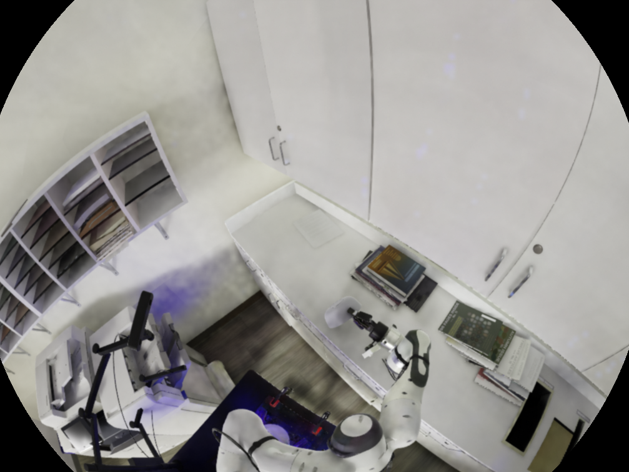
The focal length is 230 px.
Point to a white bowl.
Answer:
(336,319)

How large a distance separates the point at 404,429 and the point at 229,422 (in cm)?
42.9

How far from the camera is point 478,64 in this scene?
0.24 m

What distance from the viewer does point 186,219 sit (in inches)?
48.60

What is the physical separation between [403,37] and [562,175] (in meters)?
0.39

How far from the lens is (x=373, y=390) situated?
928 millimetres

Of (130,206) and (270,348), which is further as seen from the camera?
(270,348)

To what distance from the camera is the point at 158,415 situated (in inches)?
28.48

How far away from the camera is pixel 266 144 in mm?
986

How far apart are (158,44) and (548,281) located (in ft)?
5.25

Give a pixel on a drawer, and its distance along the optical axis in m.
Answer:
(315, 333), 1.127 m

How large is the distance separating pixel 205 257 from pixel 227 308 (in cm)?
63.9

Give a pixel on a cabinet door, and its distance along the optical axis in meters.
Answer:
(333, 112), 0.580 meters

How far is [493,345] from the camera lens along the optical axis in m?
0.72

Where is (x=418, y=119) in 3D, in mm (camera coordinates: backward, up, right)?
(-412, 246, 219)

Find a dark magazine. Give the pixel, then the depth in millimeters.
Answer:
(486, 329), 788 millimeters

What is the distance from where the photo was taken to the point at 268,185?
5.052ft

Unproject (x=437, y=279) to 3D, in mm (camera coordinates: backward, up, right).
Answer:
(-1043, -217, 622)

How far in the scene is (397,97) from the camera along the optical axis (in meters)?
0.42

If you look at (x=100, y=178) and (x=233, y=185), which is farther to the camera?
(x=233, y=185)
